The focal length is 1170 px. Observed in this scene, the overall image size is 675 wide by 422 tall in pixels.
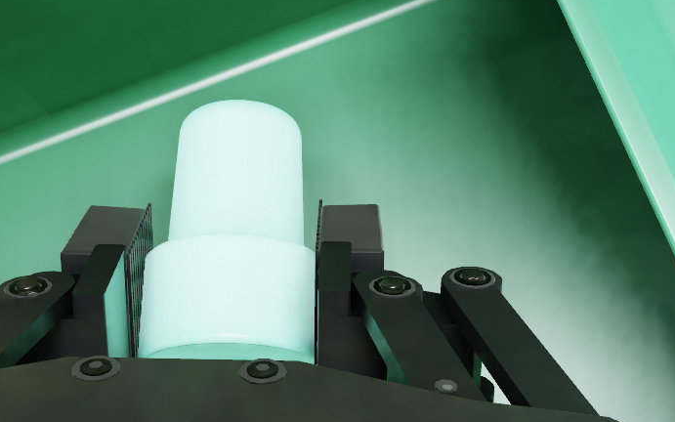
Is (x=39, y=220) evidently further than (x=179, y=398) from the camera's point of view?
Yes

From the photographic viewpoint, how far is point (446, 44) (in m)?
0.222

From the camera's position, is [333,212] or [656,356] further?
[656,356]

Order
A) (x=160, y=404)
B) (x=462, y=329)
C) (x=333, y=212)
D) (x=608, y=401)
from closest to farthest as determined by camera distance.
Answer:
1. (x=160, y=404)
2. (x=462, y=329)
3. (x=333, y=212)
4. (x=608, y=401)

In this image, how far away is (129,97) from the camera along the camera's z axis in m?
0.219

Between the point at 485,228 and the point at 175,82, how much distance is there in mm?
64

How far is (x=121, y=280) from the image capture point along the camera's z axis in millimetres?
151

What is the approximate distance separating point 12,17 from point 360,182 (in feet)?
0.236

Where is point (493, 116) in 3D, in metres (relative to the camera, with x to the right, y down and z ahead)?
(0.029, -0.018, 0.218)

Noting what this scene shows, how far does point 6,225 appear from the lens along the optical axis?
0.708 feet

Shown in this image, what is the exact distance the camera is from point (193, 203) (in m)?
0.165

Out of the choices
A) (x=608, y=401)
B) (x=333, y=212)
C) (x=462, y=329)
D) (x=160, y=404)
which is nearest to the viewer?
(x=160, y=404)

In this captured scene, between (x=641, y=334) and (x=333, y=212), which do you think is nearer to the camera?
(x=333, y=212)

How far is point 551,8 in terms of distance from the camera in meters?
0.223

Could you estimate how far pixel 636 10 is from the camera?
0.481ft

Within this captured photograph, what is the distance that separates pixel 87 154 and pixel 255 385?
0.114m

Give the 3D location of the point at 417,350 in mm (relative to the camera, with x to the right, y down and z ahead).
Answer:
(9, 15, 127)

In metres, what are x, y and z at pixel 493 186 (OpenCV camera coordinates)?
(0.029, -0.005, 0.216)

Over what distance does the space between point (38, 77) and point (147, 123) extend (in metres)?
0.027

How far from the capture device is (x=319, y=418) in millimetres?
110

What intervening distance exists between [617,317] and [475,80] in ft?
0.168

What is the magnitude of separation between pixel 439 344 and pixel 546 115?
0.327ft

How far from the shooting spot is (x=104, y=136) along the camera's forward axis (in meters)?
0.219
